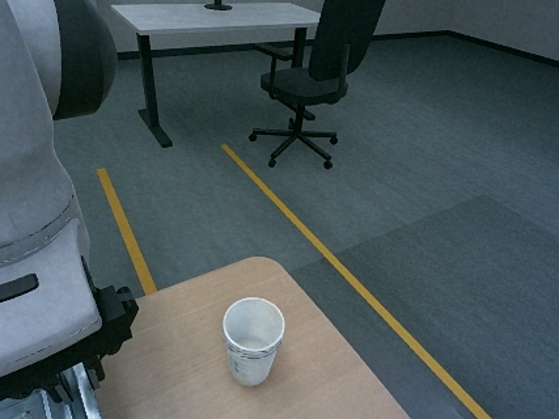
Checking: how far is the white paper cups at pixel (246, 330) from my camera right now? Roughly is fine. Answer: Roughly 49 centimeters
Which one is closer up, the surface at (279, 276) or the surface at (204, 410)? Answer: The surface at (204, 410)
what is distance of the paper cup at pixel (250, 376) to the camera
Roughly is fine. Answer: Roughly 45 centimeters
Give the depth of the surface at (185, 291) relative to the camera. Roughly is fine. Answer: Roughly 58 centimeters
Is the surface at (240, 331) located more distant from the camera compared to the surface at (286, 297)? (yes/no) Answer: No
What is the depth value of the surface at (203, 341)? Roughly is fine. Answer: Roughly 51 centimeters
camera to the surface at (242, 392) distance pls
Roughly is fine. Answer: Roughly 46 centimeters
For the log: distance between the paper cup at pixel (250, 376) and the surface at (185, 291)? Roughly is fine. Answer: Roughly 19 centimeters
